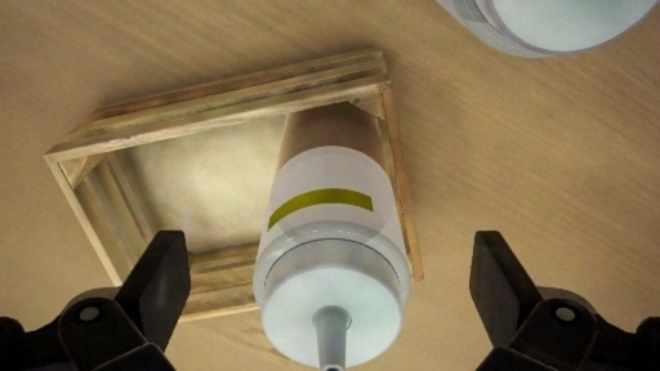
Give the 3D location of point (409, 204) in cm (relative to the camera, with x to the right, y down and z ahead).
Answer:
(3.7, 0.9, 23.5)

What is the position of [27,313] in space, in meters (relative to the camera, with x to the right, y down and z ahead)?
(-0.211, 0.090, 0.349)

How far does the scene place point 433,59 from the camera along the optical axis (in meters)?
0.262

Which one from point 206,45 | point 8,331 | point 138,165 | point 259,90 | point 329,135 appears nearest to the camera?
point 8,331

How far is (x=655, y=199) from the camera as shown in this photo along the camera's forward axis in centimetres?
30.4

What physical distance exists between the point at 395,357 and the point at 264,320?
257 millimetres

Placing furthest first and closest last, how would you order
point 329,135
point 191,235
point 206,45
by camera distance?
point 191,235 > point 206,45 > point 329,135

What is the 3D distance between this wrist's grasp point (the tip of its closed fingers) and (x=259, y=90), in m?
0.100

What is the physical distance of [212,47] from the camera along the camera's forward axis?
259 mm

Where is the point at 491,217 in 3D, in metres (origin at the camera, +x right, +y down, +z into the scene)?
(0.101, 0.020, 0.310)

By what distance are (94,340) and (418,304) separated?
0.906ft

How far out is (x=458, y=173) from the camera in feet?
0.969

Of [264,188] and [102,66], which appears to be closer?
[102,66]

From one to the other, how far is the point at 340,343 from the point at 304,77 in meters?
0.142

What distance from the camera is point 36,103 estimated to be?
274 millimetres

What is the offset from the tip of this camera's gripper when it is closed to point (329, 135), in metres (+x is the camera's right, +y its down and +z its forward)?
(0.000, -0.036, 0.031)

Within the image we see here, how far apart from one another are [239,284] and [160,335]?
162mm

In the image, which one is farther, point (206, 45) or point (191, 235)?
point (191, 235)

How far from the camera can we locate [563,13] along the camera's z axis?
0.104m

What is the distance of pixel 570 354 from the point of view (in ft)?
0.303

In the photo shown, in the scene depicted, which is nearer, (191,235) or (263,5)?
(263,5)

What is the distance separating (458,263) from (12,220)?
285 mm

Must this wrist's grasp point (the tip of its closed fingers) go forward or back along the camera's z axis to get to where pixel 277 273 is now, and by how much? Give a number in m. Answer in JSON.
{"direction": "back", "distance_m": 0.024}

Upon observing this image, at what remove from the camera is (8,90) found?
0.270m

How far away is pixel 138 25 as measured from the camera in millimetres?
254

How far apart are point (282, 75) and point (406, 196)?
0.087m

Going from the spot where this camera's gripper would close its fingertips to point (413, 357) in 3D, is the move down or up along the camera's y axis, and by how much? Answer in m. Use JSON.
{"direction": "down", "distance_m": 0.111}
